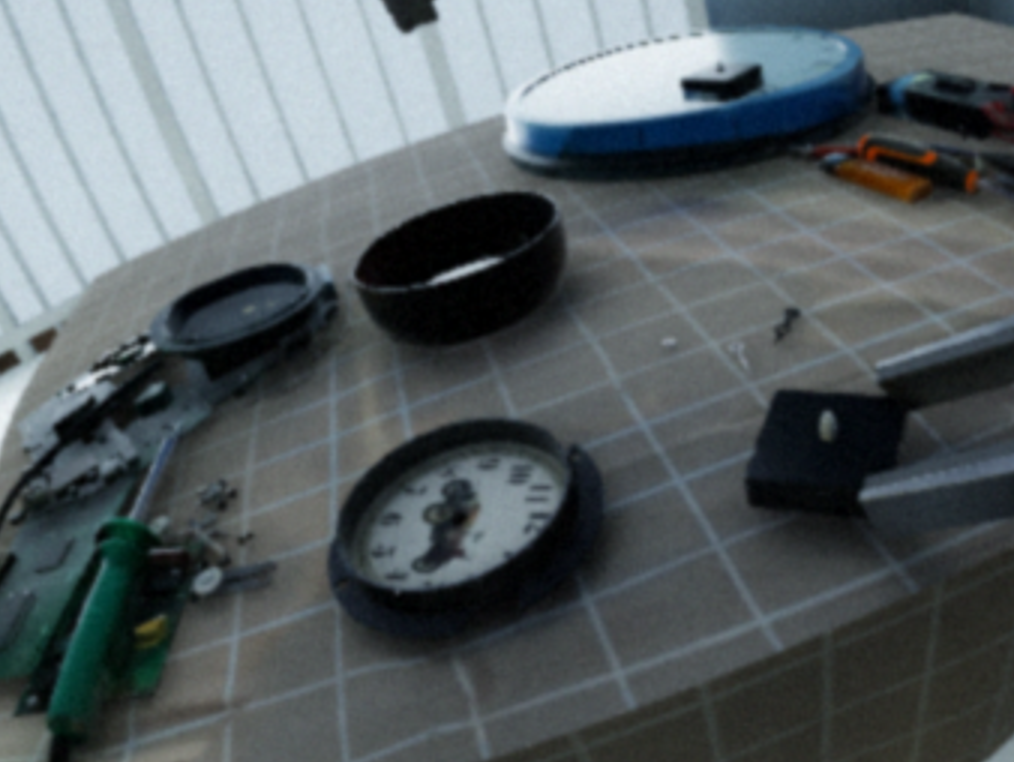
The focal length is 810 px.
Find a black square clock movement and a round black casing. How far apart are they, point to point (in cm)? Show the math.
Black square clock movement: at (823, 475), depth ≈ 28.8 cm
Round black casing: at (442, 304), depth ≈ 43.5 cm
Difference across the image ≈ 19.2 cm
Depth difference = 43.5 - 28.8 = 14.7 cm
Straight-line distance = sqrt(difference across the image^2 + depth difference^2) = sqrt(19.2^2 + 14.7^2) = 24.2 cm
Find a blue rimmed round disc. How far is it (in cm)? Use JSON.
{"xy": [601, 106], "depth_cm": 64.5}
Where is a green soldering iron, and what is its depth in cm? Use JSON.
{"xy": [76, 676], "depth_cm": 29.5}
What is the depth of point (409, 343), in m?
0.467
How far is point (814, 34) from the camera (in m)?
0.723
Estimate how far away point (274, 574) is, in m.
0.350
